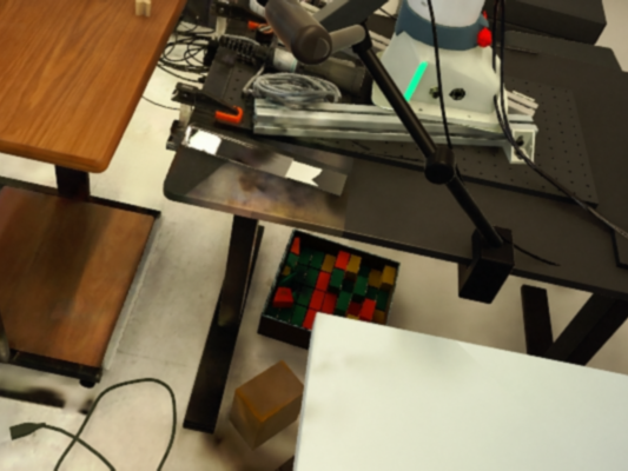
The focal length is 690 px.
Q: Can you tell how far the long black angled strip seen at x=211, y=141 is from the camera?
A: Depth: 102.2 cm.
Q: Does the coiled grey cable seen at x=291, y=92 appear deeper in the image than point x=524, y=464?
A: Yes
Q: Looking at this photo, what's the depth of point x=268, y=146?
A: Roughly 104.4 cm.
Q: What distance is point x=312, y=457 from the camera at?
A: Close to 62.8 cm.
